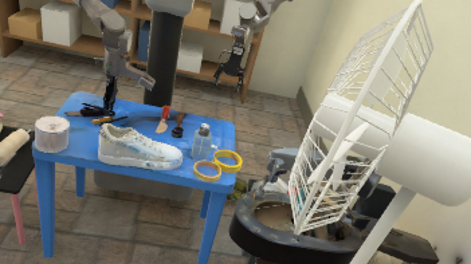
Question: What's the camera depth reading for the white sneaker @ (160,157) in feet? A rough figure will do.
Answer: 4 feet

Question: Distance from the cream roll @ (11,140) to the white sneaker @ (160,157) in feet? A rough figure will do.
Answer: 2 feet

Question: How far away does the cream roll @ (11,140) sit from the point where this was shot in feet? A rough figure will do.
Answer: 4 feet

